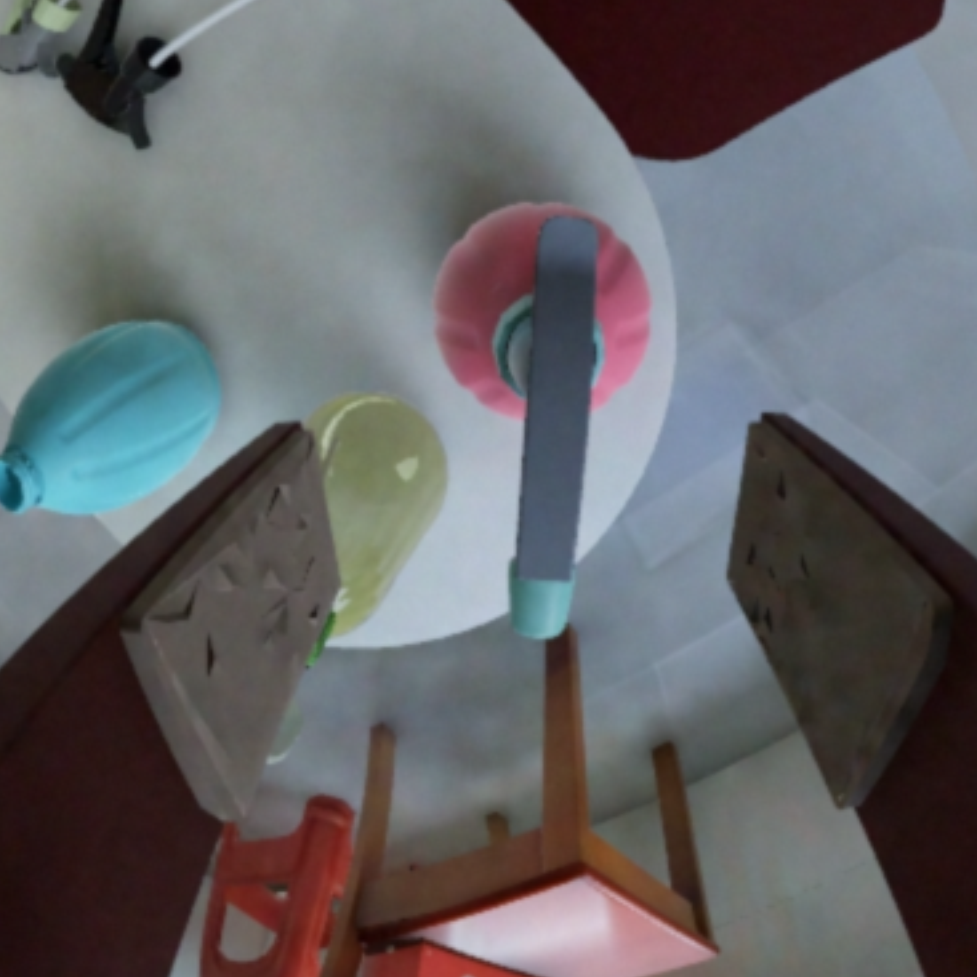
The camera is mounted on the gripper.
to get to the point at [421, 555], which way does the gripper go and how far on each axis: Left: 2.4 in / down: 5.7 in / forward: 9.3 in
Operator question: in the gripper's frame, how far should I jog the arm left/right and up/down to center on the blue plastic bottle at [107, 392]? Left: 7.1 in / down: 0.6 in
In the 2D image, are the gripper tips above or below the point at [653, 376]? Below
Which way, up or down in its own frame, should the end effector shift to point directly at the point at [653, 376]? Down
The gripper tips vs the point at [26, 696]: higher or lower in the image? Higher
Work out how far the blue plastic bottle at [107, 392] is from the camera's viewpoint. 8.1 in
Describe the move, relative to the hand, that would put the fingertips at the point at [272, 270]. Left: 5.2 in / up: 0.9 in / forward: 9.2 in
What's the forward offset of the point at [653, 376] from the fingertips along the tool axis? 9.2 in
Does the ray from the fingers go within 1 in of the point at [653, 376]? No
